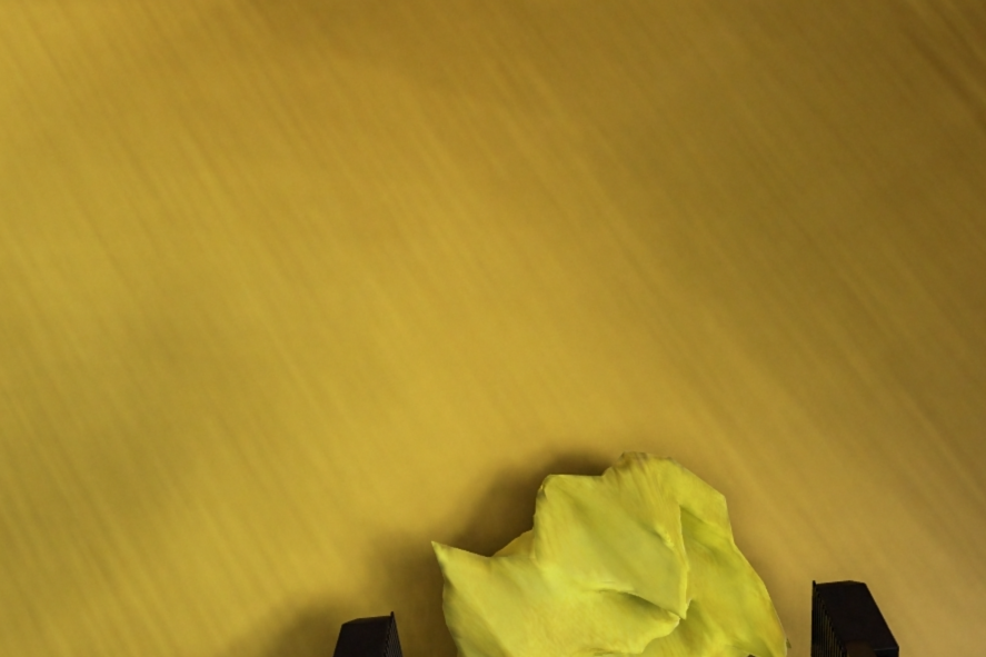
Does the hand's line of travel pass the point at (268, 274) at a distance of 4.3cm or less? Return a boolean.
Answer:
false
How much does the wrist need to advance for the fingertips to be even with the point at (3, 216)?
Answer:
about 7.7cm
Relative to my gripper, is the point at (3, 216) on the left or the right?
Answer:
left
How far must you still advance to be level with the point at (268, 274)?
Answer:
about 6.5cm
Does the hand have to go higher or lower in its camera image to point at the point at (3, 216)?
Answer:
up
